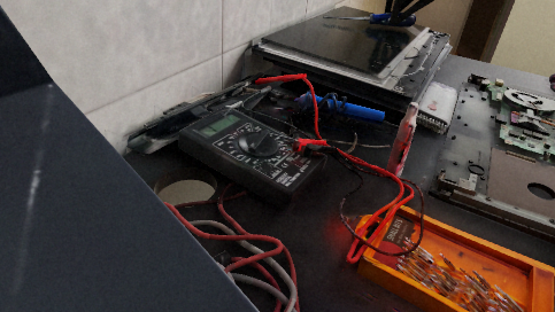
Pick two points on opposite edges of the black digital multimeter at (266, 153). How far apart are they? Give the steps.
True size ≈ 12.7 cm
Endpoints: (204, 117), (313, 180)
Size in pixels = √((313 - 204)² + (180 - 117)²) = 126 px
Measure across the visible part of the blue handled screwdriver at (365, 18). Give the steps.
True size ≈ 16.6 cm
Endpoints: (324, 16), (415, 21)
Size in pixels = √((415 - 324)² + (21 - 16)²) = 91 px
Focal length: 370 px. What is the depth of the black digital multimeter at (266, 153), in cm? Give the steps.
Depth = focal length · true size / size in pixels = 370 · 12.7 / 126 = 37.3 cm
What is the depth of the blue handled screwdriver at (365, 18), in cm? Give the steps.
Depth = focal length · true size / size in pixels = 370 · 16.6 / 91 = 67.5 cm
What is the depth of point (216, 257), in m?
0.26
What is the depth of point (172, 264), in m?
0.16
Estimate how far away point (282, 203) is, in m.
0.32
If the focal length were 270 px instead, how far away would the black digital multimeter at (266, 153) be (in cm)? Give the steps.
Depth = focal length · true size / size in pixels = 270 · 12.7 / 126 = 27.2 cm
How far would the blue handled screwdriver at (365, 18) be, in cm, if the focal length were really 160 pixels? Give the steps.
Depth = focal length · true size / size in pixels = 160 · 16.6 / 91 = 29.2 cm
